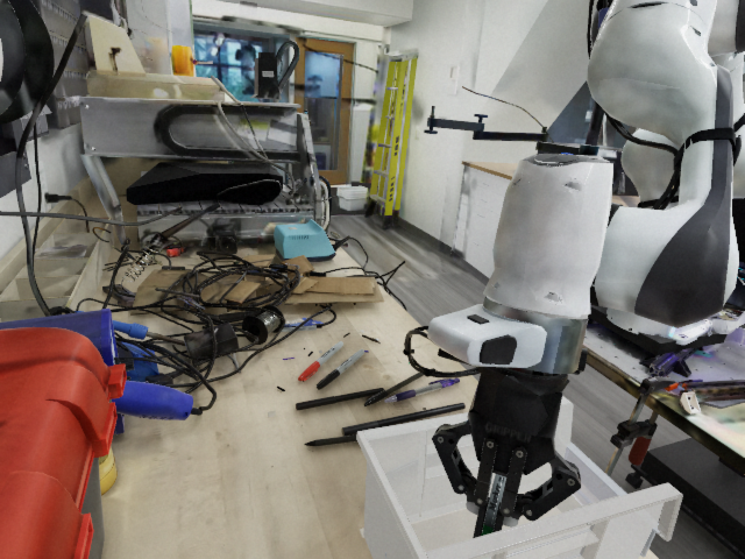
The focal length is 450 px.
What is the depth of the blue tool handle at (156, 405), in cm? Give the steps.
True span ≈ 4.2 cm
Edges: (155, 419), (160, 385)
Apparent span = √((160 − 155)² + (419 − 385)²) = 34 px
Distance = focal length × true span ÷ apparent span = 450 × 4.2 ÷ 34 = 55.6 cm
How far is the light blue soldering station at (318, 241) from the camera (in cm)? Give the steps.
True span ≈ 19.4 cm
Edges: (274, 241), (346, 241)
Apparent span = 346 − 274 = 72 px
Distance = focal length × true span ÷ apparent span = 450 × 19.4 ÷ 72 = 121.2 cm
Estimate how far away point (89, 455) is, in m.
0.314
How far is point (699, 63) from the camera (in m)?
0.428
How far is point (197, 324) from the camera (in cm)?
82.8
